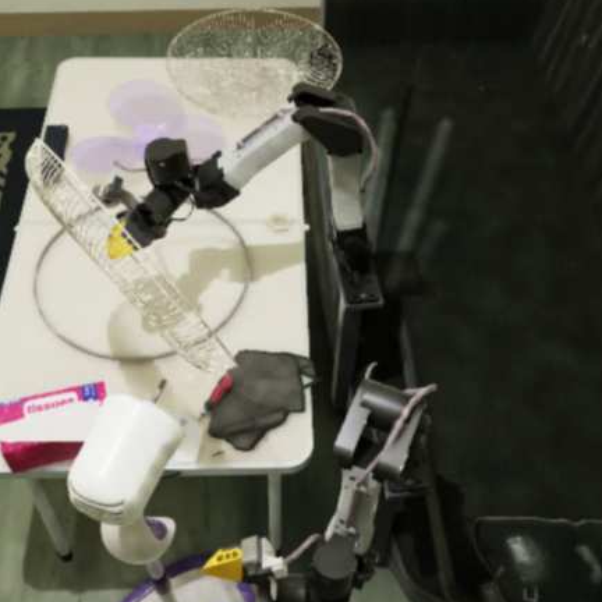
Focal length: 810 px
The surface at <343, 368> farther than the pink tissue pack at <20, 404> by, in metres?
around 0.57 m
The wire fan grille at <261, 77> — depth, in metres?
around 2.11 m
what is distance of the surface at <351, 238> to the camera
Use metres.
around 1.59 m
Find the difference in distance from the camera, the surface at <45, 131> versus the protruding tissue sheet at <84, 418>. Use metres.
around 0.57 m
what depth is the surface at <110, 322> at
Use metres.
around 1.63 m
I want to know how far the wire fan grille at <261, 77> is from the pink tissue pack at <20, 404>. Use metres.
around 1.10 m
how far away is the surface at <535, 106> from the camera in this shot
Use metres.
around 2.33 m
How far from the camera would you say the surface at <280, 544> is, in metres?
around 1.87 m
